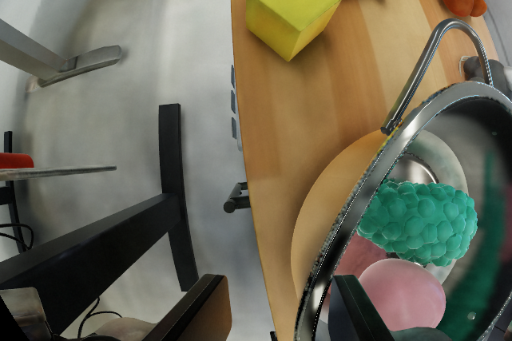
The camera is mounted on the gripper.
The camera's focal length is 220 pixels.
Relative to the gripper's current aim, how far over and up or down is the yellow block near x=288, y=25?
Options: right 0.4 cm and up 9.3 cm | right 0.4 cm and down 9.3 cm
right 0.4 cm and up 9.3 cm

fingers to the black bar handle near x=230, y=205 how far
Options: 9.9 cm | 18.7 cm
18.7 cm

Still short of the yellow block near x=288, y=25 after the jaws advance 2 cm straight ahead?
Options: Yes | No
No

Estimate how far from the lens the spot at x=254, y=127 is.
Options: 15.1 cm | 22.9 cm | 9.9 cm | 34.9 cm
9.9 cm

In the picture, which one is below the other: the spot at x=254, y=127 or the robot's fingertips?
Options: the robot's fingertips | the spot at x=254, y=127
the robot's fingertips

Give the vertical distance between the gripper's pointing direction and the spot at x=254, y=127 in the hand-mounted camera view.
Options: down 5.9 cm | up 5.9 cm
up 5.9 cm

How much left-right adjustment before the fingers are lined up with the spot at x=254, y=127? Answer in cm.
left 1.1 cm

